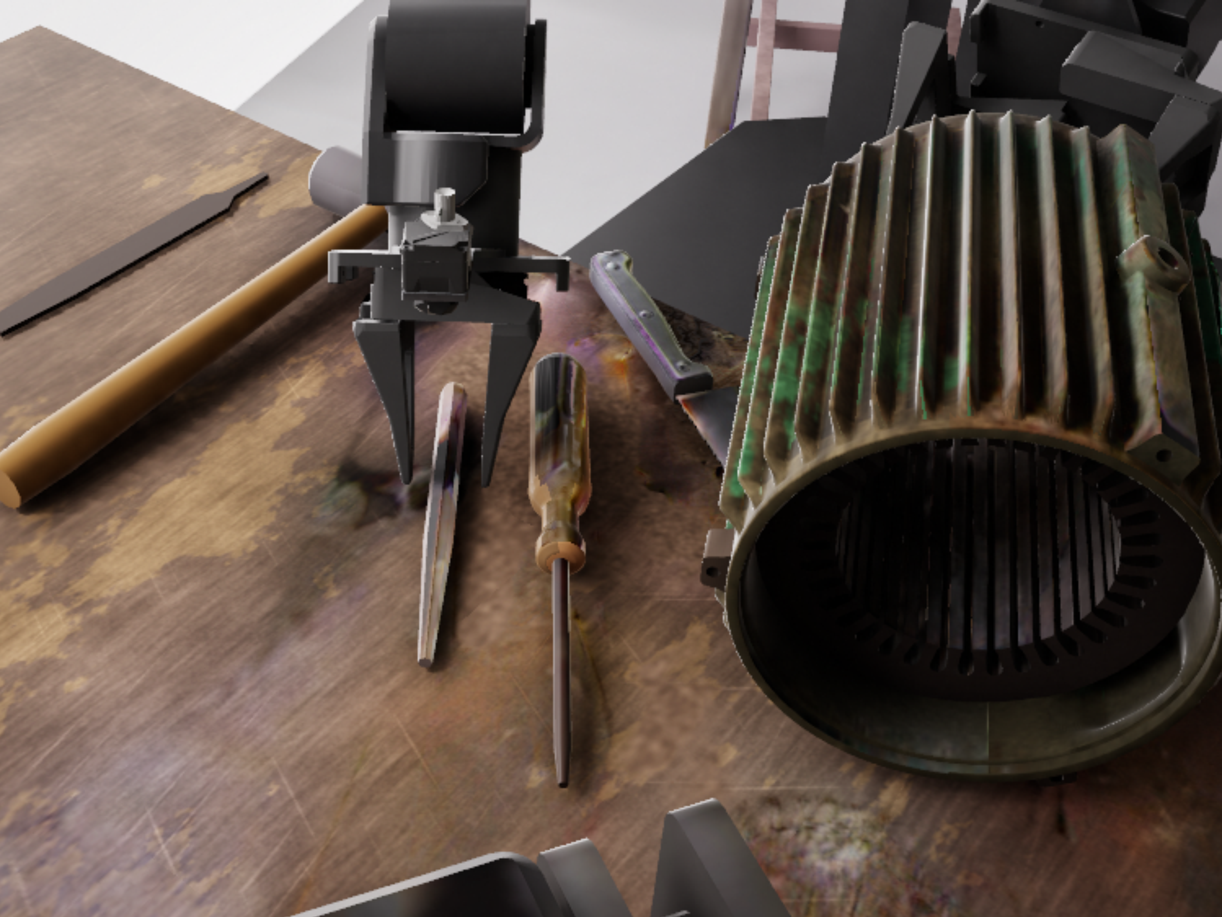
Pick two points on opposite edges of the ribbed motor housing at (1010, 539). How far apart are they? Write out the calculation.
Actual span ≈ 25.9 cm
Edges: (980, 781), (1063, 122)
Apparent span = √((1063 - 980)² + (781 - 122)²) = 664 px
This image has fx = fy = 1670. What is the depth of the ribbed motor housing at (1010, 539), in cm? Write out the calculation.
Distance from the camera = focal length × actual span / apparent span = 1670 × 25.9 / 664 = 65.1 cm
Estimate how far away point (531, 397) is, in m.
0.780
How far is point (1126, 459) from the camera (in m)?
0.519
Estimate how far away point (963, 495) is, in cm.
69.8
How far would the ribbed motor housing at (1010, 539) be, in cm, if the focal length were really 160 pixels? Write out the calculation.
Distance from the camera = focal length × actual span / apparent span = 160 × 25.9 / 664 = 6.2 cm
